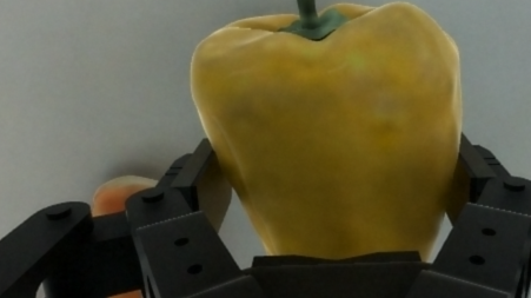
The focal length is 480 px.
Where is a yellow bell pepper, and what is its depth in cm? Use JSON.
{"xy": [305, 164], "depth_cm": 11.6}
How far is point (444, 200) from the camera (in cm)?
12.4
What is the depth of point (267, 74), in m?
0.11
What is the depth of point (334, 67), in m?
0.11
